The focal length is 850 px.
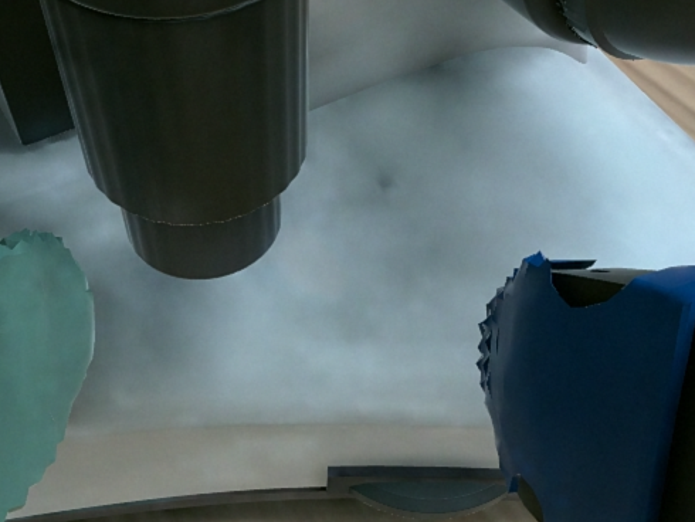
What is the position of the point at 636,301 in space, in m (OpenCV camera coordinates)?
(0.021, 0.003, 0.064)

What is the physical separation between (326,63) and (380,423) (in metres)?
0.064

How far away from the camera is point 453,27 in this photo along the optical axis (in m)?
0.164

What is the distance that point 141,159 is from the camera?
0.088m

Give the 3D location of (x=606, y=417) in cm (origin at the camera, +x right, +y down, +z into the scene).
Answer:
(2.0, 1.2, 6.8)

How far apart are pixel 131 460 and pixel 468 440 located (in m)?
0.061

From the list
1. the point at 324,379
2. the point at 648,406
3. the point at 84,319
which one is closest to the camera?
the point at 648,406

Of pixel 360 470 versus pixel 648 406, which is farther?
pixel 360 470

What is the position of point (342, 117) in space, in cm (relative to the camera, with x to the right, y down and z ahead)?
(-0.1, -2.7, 16.0)

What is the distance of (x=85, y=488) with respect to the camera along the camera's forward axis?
0.159 m

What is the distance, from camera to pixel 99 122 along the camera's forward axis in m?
0.087

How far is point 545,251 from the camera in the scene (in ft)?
0.525

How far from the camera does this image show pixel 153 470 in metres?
0.157

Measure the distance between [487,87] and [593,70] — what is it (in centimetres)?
4.2

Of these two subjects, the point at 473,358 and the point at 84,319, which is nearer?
the point at 84,319

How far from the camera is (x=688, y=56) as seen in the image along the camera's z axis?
4.15 inches

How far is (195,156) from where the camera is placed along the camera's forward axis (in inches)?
3.45

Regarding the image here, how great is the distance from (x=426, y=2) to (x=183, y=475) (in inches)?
3.88

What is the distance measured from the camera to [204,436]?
0.491 ft

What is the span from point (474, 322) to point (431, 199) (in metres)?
0.024

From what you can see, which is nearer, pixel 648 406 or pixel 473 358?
pixel 648 406

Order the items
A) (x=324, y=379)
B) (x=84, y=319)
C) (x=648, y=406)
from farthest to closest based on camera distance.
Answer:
(x=324, y=379) > (x=84, y=319) > (x=648, y=406)
